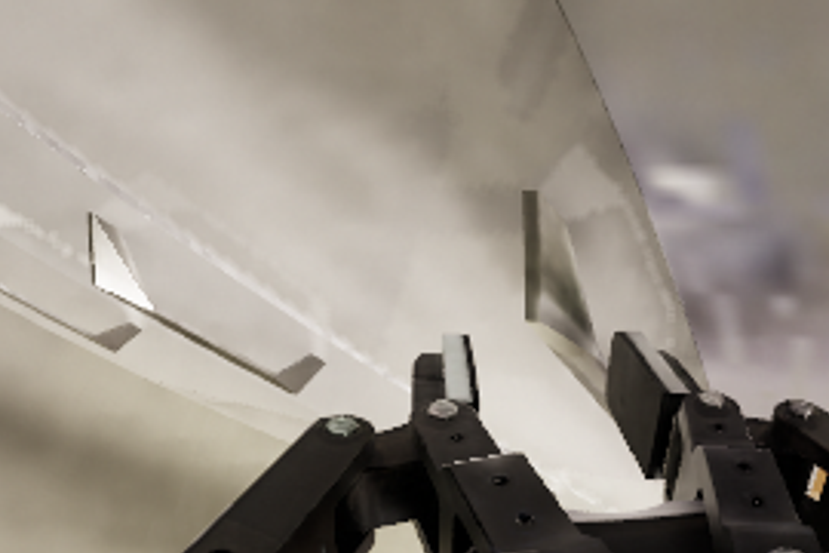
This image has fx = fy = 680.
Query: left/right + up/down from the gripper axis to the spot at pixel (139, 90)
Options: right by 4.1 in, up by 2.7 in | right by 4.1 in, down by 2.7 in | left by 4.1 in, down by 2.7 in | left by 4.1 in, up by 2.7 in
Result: left by 4.1 in, up by 2.7 in
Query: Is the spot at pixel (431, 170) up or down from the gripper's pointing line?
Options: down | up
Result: up
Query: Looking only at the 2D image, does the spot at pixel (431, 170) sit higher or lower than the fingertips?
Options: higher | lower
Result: higher
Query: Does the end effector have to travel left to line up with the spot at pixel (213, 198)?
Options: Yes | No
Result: Yes
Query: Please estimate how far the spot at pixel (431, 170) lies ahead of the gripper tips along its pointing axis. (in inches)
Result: 0.3 in
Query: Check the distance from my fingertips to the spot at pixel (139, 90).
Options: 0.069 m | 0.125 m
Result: 0.125 m
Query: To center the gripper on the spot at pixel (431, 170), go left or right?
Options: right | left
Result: left
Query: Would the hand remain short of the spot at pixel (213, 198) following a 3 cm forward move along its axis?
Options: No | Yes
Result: Yes
